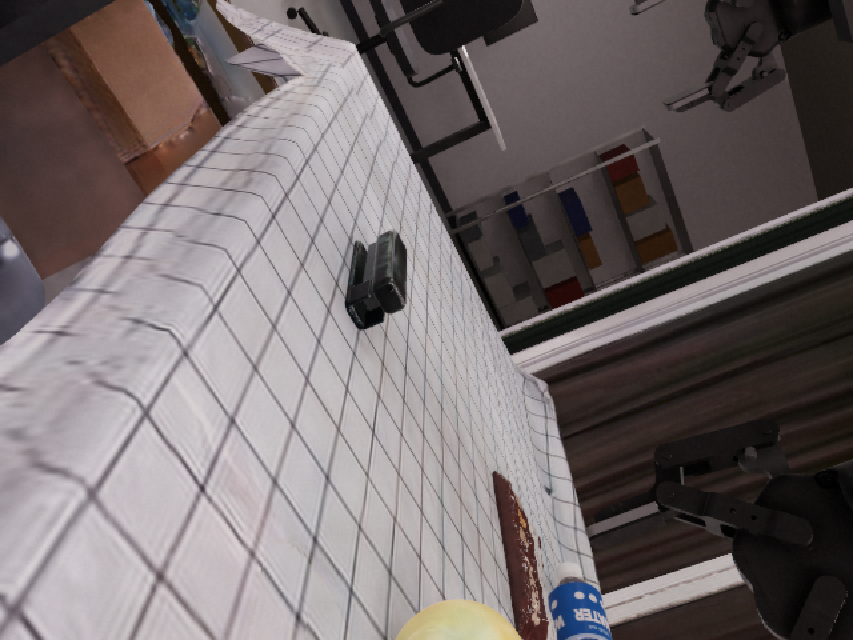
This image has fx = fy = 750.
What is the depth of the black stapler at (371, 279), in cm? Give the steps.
Physical size ≈ 4.6 cm
Edge pixels: (348, 279), (406, 279)
Size in pixels = 406 − 348 = 58 px
Distance from the camera = focal length × physical size / size in pixels = 750 × 4.6 / 58 = 59.5 cm
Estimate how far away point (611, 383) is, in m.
1.334
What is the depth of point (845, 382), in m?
1.133
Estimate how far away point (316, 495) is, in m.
0.390
